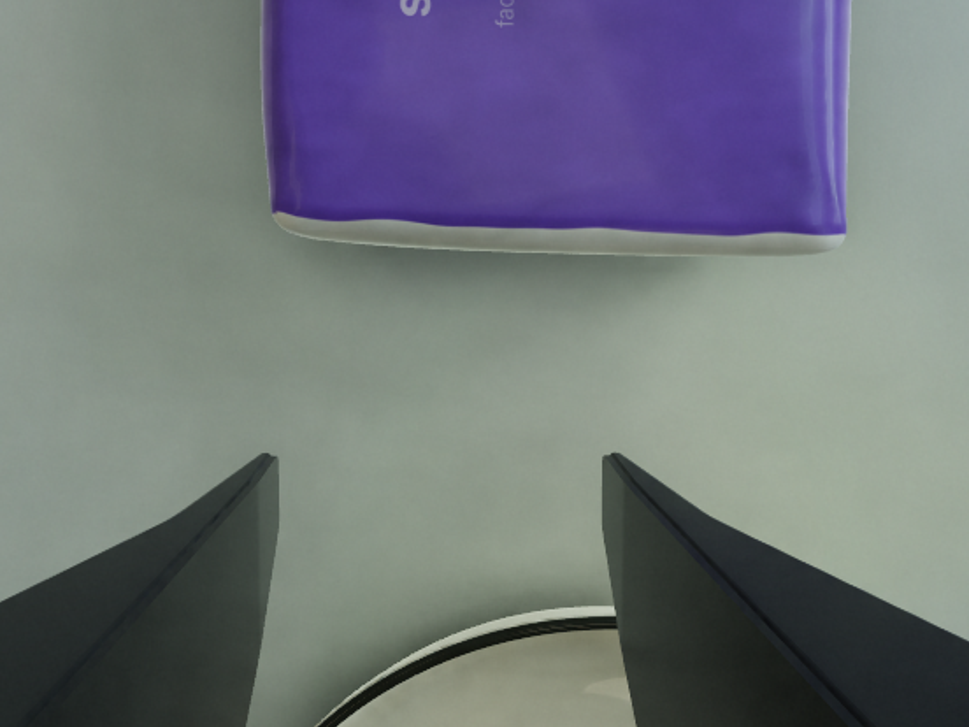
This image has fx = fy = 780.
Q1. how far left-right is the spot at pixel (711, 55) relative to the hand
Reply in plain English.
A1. Centering the tool tip on the spot at pixel (711, 55) calls for a sideways translation of 45 millimeters right.

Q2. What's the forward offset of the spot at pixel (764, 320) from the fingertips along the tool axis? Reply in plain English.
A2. Measured along the approach axis, the fingertips are short of the spot at pixel (764, 320) by 69 millimeters.

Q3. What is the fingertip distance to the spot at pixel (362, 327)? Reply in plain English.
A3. The spot at pixel (362, 327) is located 77 millimeters from the end effector's fingertips.

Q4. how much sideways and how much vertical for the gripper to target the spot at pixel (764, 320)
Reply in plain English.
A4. Centering the claw on the spot at pixel (764, 320) means moving it 79 millimeters right and 19 millimeters up.

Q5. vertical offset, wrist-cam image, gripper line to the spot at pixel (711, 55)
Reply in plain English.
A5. In the gripper frame, the spot at pixel (711, 55)'s up/down displacement from the approach line is 69 millimeters up.

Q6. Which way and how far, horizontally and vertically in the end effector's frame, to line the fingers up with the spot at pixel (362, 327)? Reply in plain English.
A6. To center the spot at pixel (362, 327) on the tool axis, the gripper moves 19 millimeters left and 16 millimeters up.

